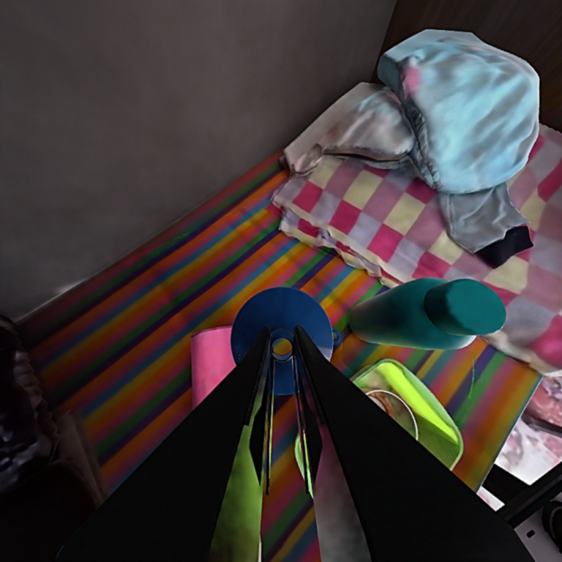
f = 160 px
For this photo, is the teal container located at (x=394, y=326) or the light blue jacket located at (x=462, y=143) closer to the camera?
teal container
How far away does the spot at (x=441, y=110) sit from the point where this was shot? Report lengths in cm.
31.0
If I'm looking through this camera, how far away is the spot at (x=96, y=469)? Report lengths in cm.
33.0
